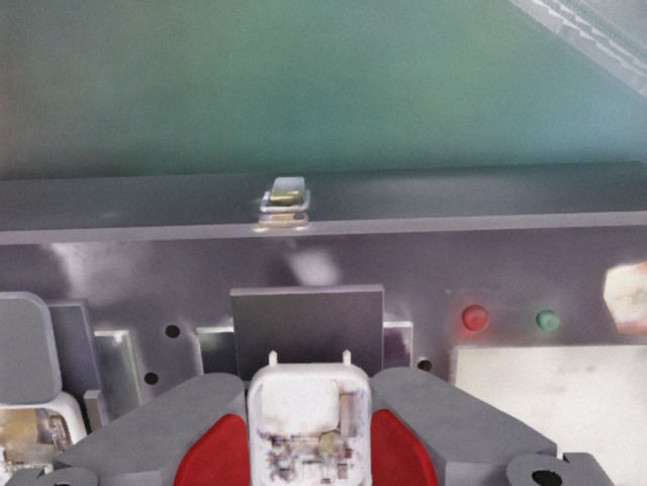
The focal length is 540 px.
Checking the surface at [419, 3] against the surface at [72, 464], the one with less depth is the surface at [72, 464].
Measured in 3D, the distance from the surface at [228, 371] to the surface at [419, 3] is 0.17m.
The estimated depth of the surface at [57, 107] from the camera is 0.25m.
